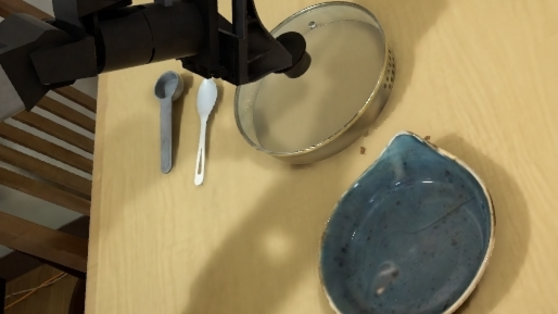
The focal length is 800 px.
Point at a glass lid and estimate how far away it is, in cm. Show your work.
Position in the image: (320, 112)
Edges: (273, 157), (365, 8)
Size in the image = √((365 − 273)² + (157 − 8)²) = 175 px
True size ≈ 20.2 cm
Distance from the camera = focal length × true size ÷ size in the image = 800 × 20.2 ÷ 175 = 92.3 cm
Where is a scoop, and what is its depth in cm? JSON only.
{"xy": [164, 90], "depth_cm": 107.6}
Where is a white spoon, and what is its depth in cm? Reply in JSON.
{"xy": [203, 97], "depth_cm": 103.2}
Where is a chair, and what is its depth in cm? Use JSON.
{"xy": [53, 245], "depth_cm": 117.2}
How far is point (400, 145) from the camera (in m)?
0.792
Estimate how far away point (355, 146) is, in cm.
87.5
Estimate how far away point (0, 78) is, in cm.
64.9
